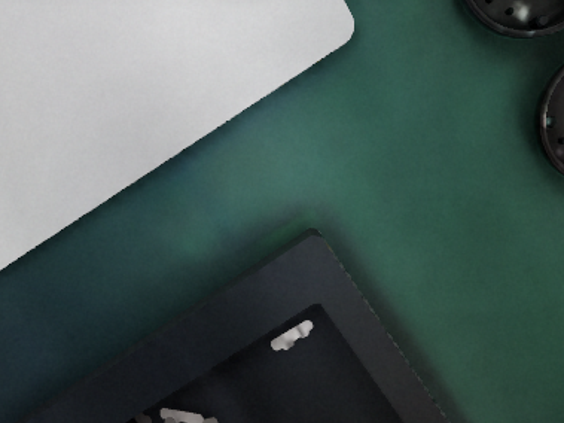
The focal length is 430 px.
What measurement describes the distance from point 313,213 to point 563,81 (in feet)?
0.29

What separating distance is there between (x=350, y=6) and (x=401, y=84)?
29 millimetres

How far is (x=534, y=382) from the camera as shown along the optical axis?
155mm

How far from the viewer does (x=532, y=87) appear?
0.14 m

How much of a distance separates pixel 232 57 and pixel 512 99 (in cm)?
9.0

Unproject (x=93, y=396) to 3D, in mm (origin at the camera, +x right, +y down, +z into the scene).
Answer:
(-65, 64, 144)

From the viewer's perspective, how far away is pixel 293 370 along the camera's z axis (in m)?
0.15

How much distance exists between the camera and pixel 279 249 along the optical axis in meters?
0.14

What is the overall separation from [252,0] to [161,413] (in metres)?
0.14

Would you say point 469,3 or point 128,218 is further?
point 128,218

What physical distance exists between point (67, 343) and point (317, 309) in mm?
93

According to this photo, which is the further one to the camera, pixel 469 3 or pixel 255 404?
pixel 255 404

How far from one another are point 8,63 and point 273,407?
5.81 inches

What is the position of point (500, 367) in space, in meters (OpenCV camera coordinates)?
(0.078, 0.055, 0.154)

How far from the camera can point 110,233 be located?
14.7 cm

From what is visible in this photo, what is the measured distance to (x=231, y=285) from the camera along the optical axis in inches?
5.54

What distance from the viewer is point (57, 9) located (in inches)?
5.22

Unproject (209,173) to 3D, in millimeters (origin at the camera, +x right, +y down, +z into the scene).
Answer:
(-25, -13, 143)

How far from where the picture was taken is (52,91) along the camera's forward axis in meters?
0.14

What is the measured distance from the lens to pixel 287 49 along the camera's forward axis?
13.4 cm
